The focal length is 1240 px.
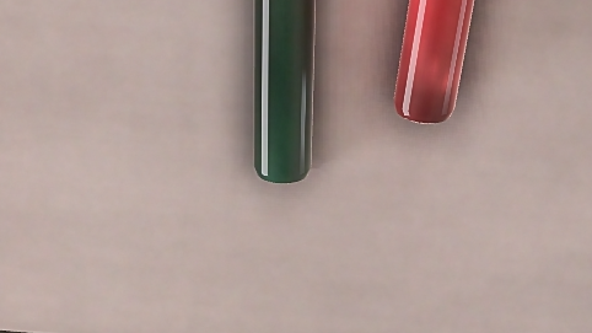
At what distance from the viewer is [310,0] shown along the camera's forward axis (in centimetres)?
11.7

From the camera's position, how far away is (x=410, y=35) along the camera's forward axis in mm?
116

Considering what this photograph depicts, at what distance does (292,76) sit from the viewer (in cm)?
11.9

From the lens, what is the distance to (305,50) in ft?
0.389

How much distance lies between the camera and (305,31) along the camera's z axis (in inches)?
4.64

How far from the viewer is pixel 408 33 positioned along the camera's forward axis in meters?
0.117

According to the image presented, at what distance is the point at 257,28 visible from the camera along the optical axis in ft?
0.389

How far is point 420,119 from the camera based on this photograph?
11.9cm
